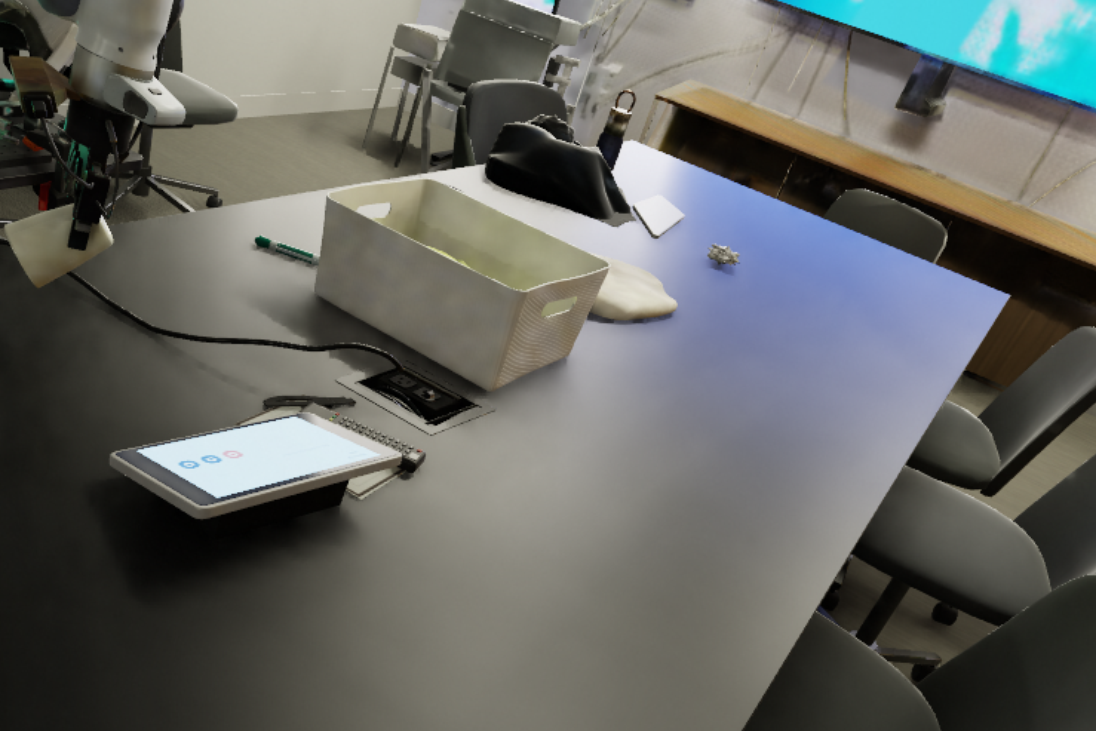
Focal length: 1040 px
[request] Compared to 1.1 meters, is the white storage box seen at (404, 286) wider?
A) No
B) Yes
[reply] A
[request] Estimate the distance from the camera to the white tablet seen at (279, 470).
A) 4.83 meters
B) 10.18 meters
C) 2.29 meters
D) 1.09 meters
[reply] D
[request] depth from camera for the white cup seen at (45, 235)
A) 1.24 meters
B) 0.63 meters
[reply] A
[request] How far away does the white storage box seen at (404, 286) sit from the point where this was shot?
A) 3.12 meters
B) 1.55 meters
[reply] B
